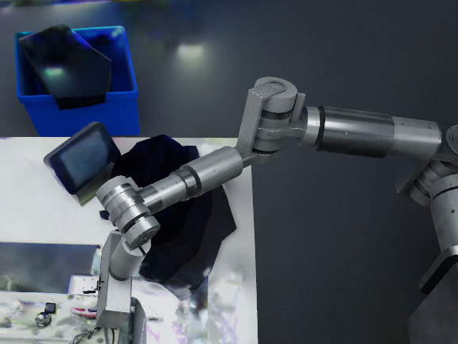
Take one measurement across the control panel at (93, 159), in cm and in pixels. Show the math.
True size ≈ 21.7 cm
Edge pixels: (59, 184), (115, 144)
Size in pixels = √((115 − 59)² + (184 − 144)²) = 69 px
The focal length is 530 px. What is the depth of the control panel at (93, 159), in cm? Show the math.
Distance = focal length × true size / size in pixels = 530 × 21.7 / 69 = 166.7 cm
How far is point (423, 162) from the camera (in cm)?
98.4
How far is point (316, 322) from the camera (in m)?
2.34
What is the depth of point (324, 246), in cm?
255.1
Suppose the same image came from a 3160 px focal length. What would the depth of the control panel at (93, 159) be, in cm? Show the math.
Distance = focal length × true size / size in pixels = 3160 × 21.7 / 69 = 993.8 cm
